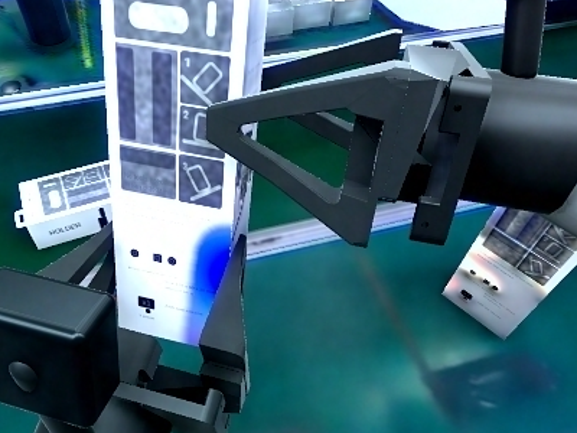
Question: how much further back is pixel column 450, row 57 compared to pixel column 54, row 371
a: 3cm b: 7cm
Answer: b

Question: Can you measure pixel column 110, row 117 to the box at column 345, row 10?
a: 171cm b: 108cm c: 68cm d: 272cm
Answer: c

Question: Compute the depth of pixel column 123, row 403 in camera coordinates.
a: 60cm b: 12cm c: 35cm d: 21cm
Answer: d

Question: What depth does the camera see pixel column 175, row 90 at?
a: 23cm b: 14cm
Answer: a

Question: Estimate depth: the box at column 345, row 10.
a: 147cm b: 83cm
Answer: b

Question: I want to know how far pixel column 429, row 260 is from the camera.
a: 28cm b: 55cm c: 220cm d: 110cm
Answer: b

